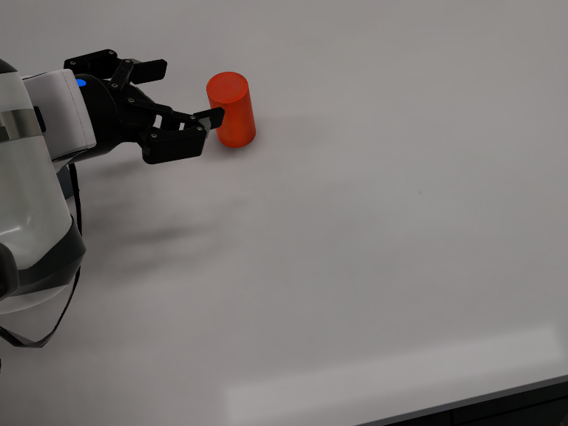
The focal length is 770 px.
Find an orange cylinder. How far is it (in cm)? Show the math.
Pixel: (231, 83)
Edge pixels: (224, 71), (237, 147)
Span in the image = sqrt((237 - 224)**2 + (147 - 71)**2) = 77 px
True span ~ 9.1 cm
Distance = focal length * true span / span in the image = 770 * 9.1 / 77 = 91.0 cm
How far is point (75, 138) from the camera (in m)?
0.594
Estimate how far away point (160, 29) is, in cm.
98.5
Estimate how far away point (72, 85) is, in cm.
59.5
